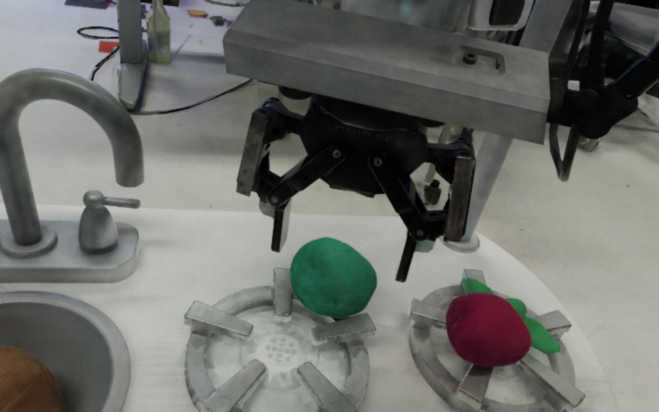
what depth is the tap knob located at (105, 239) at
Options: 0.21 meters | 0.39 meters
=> 0.39 meters
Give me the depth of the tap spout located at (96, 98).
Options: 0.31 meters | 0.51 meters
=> 0.31 meters
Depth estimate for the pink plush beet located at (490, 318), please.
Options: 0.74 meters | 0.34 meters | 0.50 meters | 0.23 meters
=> 0.34 meters
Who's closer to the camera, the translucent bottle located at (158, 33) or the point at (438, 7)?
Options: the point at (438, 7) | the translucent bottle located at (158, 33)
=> the point at (438, 7)
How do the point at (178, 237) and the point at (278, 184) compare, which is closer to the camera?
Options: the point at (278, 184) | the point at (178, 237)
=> the point at (278, 184)
